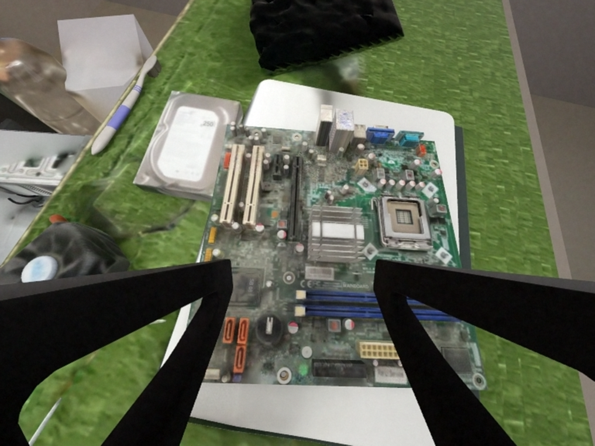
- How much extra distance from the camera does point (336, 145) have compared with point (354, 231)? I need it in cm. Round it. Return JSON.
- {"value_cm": 5}
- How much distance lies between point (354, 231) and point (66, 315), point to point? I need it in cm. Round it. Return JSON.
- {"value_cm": 16}
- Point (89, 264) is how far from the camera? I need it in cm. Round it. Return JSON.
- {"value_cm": 17}
